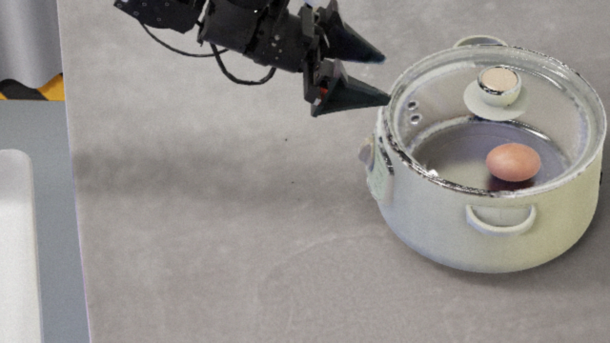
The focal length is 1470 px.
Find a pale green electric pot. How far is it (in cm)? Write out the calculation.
Location: (462, 215)
Edges: (366, 177), (591, 219)
Apparent span = √((591 − 366)² + (219 − 177)²) = 229 px
Actual span ≈ 24.9 cm
Distance from the camera = focal length × actual span / apparent span = 1470 × 24.9 / 229 = 159.8 cm
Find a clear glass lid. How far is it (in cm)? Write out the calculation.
Location: (452, 108)
Edges: (384, 119), (605, 119)
Apparent span = 605 − 384 = 221 px
Actual span ≈ 23.7 cm
Distance from the camera = focal length × actual span / apparent span = 1470 × 23.7 / 221 = 157.6 cm
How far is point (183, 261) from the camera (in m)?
1.624
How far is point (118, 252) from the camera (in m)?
1.636
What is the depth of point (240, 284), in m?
1.600
